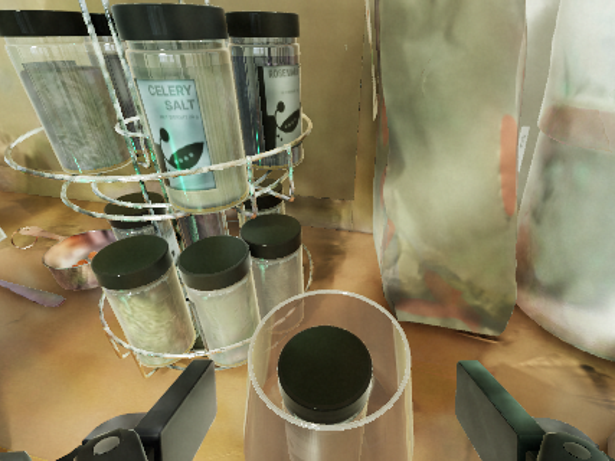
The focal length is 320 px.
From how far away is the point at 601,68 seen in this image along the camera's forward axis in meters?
0.181

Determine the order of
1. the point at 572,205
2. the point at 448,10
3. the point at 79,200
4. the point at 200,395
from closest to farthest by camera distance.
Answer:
1. the point at 200,395
2. the point at 448,10
3. the point at 572,205
4. the point at 79,200

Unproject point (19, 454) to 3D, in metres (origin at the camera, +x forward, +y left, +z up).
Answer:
(0.070, 0.059, -0.046)

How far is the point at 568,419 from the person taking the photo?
20.8 cm

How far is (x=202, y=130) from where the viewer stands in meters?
0.148

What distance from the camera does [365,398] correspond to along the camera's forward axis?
14.0cm

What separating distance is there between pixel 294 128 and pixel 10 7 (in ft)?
1.425

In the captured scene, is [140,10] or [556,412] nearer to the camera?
[140,10]

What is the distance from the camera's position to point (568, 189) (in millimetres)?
218

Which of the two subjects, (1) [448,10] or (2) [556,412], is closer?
(1) [448,10]

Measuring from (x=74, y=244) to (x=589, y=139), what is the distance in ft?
1.588

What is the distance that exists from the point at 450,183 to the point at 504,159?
0.120 feet

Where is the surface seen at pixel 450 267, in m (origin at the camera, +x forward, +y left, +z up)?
(0.250, -0.116, -0.030)

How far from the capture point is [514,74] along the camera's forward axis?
6.84 inches

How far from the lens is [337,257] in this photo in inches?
14.66

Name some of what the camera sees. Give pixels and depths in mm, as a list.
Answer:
- wire spice rack (15,143): 191 mm
- glass spice jar (203,133): 149 mm
- metal container (65,249): 366 mm
- paper bag (427,54): 187 mm

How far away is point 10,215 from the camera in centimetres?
48.2

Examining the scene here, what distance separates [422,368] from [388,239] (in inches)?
4.17
